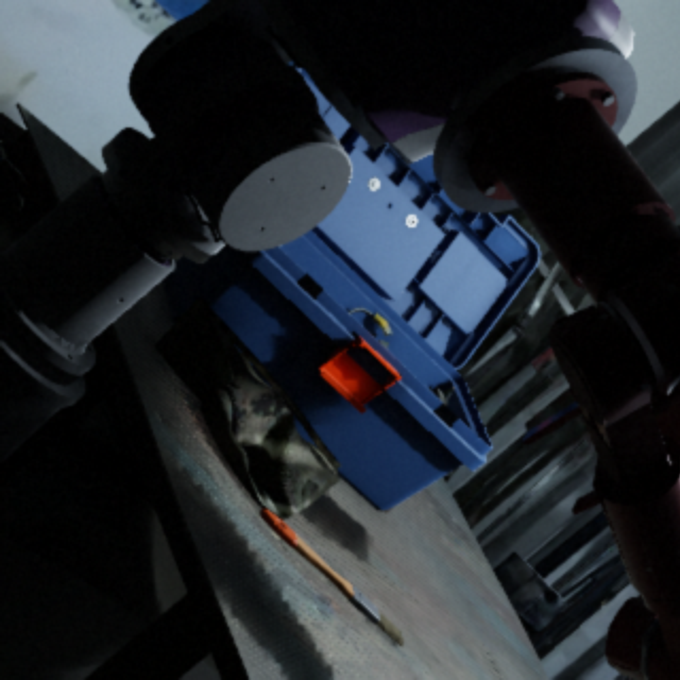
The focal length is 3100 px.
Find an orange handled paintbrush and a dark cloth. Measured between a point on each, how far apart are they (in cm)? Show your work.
Orange handled paintbrush: at (275, 525), depth ≈ 268.5 cm
Dark cloth: at (230, 413), depth ≈ 274.7 cm
Offset across the image ≈ 10.6 cm
Depth offset = 274.7 − 268.5 = 6.2 cm
Distance = √(offset across the image² + depth offset²) = √(10.6² + 6.2²) = 12.3 cm
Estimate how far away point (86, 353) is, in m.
2.55
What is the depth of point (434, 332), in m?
3.16
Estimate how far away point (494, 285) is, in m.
3.18
